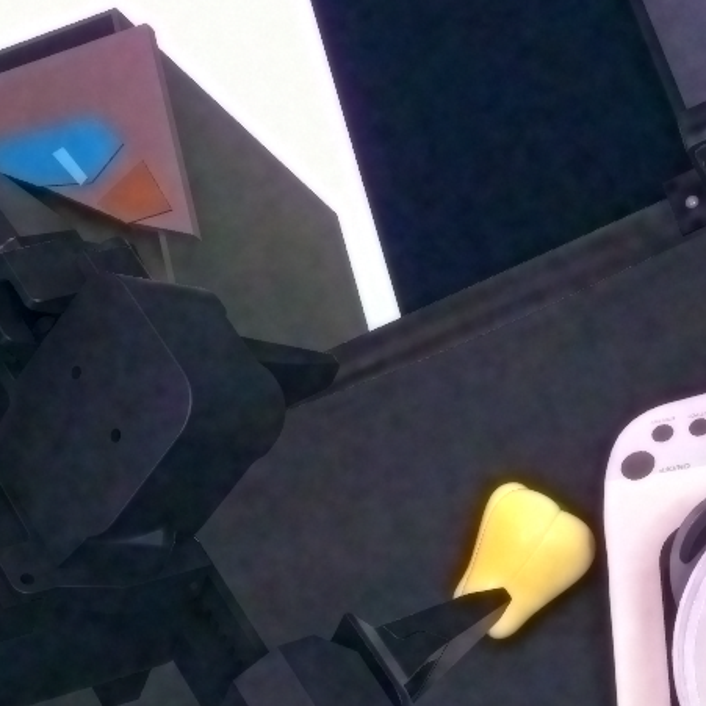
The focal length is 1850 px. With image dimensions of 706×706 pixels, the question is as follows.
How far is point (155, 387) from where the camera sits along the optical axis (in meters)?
0.403

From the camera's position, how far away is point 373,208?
3.338 feet

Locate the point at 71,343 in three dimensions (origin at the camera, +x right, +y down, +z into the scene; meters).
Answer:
(-0.064, -0.002, 0.421)

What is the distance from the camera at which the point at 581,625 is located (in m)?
0.729

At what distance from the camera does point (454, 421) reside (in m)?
0.787

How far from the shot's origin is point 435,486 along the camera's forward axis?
2.559 ft

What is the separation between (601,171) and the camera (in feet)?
3.126

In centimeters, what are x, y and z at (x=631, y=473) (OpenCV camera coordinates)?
(10.7, 4.6, 70.5)

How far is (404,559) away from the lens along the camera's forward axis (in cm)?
77.4

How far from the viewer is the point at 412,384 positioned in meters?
0.803

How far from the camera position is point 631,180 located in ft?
3.094
